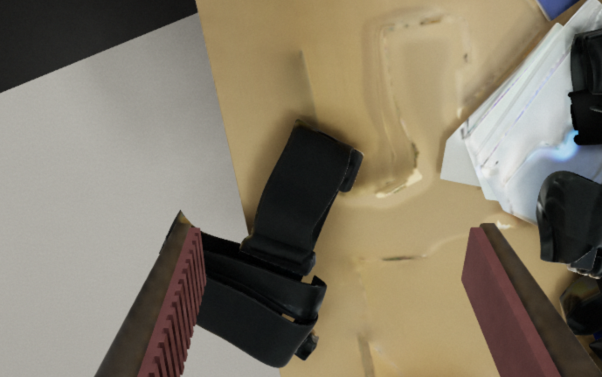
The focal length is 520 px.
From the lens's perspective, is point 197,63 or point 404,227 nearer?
point 404,227

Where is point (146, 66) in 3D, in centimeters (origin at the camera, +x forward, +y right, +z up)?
(104.1, -30.7, 24.1)

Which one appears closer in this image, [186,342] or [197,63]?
[186,342]

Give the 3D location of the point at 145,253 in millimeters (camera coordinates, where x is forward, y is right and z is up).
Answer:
(1231, -363, -151)

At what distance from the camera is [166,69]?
1042 millimetres

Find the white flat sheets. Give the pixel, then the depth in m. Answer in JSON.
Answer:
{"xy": [480, 156], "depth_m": 0.296}

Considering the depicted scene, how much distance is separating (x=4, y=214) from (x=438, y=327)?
113.8cm

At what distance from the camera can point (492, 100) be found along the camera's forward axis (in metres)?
0.284

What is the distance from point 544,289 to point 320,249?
15.2 centimetres

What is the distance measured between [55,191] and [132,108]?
278 millimetres

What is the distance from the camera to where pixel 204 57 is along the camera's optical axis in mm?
1028

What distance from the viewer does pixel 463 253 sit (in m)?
0.337

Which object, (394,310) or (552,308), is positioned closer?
(552,308)

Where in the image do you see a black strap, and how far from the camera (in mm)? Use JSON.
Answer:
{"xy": [275, 243], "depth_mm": 304}

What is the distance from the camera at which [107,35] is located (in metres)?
0.692

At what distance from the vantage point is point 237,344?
1.052ft

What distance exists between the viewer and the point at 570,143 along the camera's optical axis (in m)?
0.287

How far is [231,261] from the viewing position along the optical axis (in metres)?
0.309

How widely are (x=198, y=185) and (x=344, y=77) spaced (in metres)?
0.894
